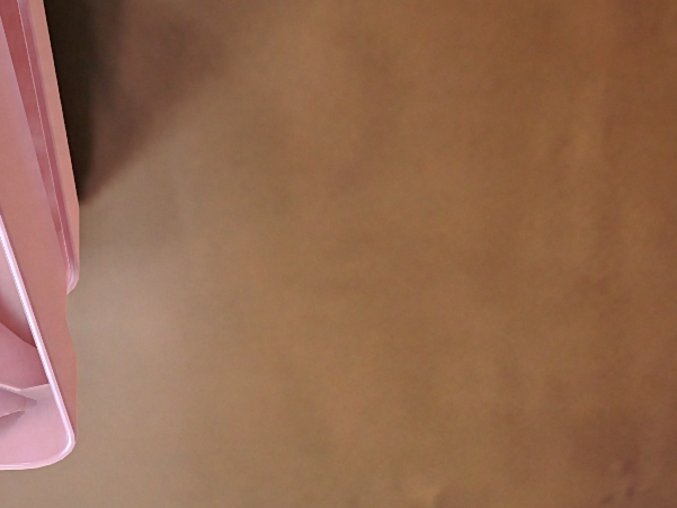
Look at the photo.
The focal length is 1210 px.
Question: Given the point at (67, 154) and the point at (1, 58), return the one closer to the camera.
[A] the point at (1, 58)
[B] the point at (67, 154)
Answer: [A] the point at (1, 58)

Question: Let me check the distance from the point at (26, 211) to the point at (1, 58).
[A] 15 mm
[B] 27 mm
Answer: [A] 15 mm

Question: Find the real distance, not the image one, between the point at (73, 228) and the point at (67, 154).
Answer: 9 mm

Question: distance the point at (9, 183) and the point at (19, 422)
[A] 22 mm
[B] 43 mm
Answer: [B] 43 mm

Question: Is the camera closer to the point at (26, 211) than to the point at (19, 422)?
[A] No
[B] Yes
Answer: [B] Yes

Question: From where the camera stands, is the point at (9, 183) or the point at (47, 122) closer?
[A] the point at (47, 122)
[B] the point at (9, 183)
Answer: [B] the point at (9, 183)

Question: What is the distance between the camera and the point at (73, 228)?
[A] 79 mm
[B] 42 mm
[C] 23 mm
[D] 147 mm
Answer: [D] 147 mm

